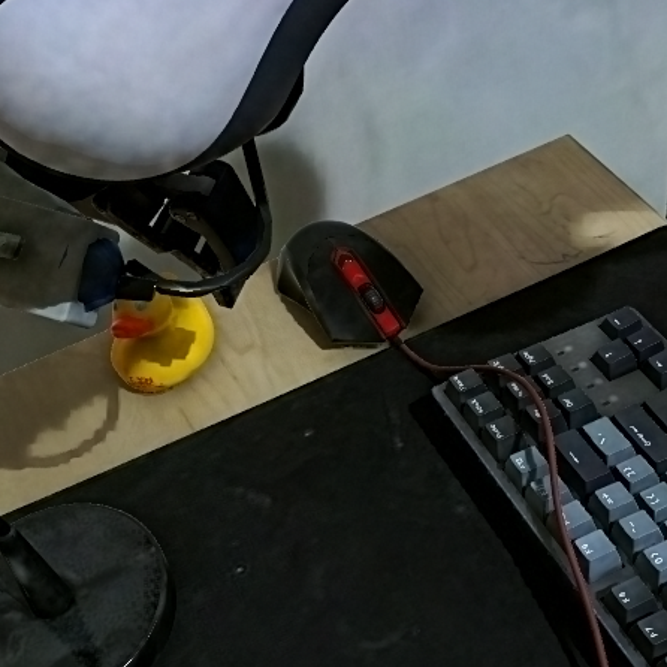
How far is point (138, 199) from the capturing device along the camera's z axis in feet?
1.529

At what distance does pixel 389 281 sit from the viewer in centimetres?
64.1

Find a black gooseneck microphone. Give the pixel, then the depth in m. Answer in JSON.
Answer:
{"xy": [103, 628], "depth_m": 0.506}

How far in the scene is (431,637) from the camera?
0.498 m

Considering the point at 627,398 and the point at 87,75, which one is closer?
the point at 87,75

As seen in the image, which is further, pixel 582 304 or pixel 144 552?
pixel 582 304

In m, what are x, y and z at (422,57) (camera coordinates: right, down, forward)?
(0.091, -0.283, 1.075)

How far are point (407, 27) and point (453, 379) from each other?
58.9 cm

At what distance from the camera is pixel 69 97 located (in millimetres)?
245

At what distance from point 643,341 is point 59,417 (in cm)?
35.1

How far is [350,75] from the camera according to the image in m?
1.051

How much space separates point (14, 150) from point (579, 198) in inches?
19.74

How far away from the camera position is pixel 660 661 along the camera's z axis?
0.436 meters

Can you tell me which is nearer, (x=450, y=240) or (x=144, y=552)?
(x=144, y=552)

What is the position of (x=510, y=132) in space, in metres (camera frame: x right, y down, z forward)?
(0.202, -0.229, 1.192)

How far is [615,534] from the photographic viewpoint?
0.488 m

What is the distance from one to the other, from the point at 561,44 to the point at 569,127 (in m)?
0.116

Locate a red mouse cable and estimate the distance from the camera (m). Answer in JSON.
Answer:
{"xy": [592, 621], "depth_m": 0.461}

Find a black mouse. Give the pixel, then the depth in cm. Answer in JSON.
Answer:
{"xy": [385, 298], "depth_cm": 63.3}

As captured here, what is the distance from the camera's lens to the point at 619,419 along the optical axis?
530 millimetres
